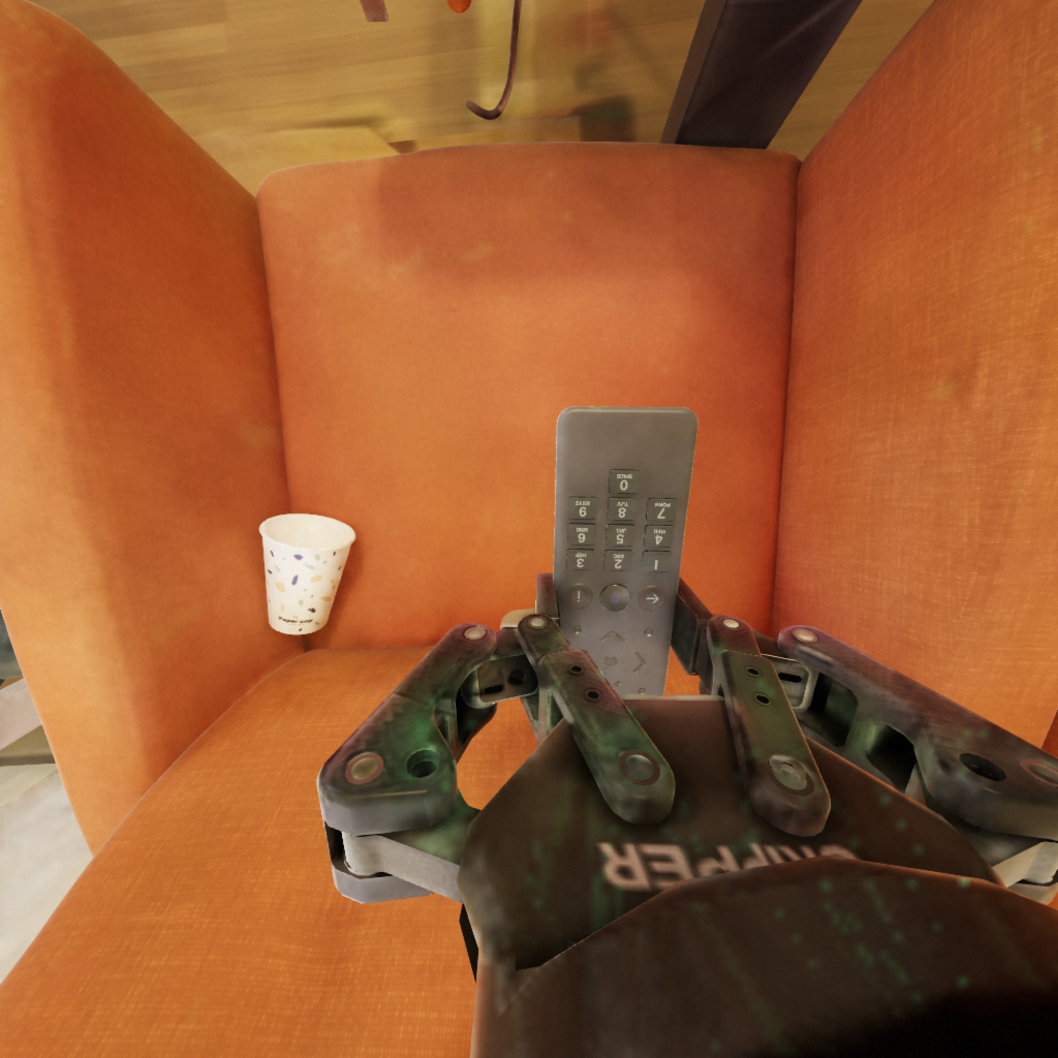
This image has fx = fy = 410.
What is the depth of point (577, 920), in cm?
5.4
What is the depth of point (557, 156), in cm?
40.7
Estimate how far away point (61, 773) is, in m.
0.321
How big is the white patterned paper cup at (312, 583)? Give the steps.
Physical span ≈ 12.8 cm
Edges: (305, 514), (317, 630)
Apparent span = √((317 - 305)² + (630 - 514)²) = 117 px
